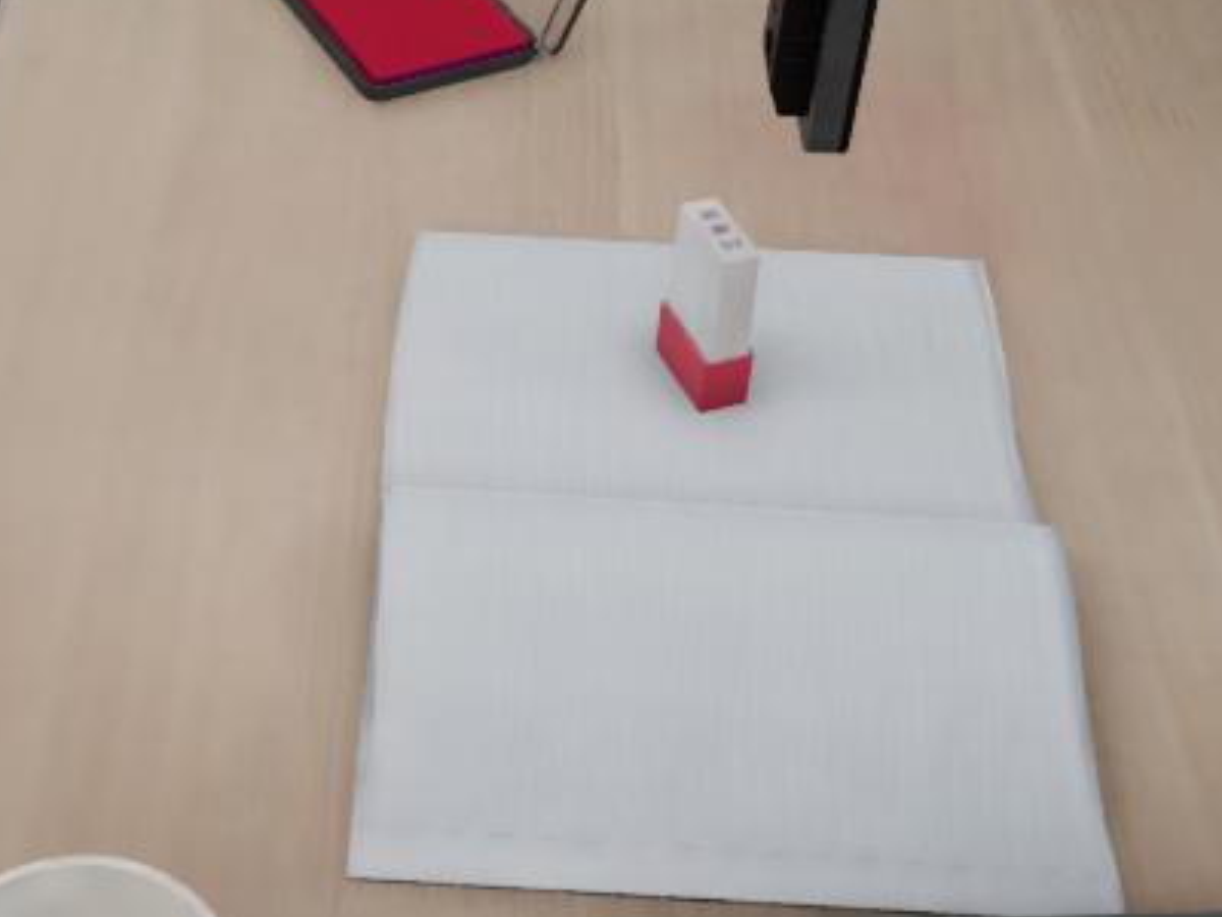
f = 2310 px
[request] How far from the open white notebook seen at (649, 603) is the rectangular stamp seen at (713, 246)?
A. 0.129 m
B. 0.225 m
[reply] A.
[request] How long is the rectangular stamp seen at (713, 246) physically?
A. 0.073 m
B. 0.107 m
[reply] A.
